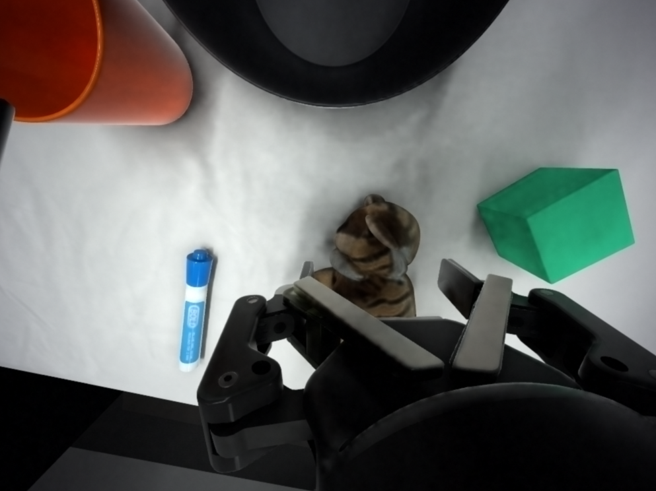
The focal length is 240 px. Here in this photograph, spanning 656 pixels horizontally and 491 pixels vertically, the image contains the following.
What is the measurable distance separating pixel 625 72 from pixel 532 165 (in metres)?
0.077

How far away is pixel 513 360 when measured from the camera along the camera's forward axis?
7.7 centimetres

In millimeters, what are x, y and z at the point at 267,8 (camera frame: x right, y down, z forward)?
(-37, -145, 150)

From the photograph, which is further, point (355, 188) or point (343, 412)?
point (355, 188)

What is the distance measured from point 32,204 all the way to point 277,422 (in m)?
0.266

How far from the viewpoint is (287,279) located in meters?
0.215

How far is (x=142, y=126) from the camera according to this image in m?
0.176

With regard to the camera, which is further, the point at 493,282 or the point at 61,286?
the point at 61,286

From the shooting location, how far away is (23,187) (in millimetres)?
189

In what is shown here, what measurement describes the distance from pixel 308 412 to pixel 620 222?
20.7 centimetres

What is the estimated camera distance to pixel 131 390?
257 mm

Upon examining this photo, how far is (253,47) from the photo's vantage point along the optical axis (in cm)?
14.5

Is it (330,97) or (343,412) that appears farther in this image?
(330,97)

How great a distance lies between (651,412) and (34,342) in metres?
0.415

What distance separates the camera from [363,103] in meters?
0.111

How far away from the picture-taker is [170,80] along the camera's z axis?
13.7 cm

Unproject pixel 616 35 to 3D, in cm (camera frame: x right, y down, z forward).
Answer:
(19.0, -13.8, 15.8)
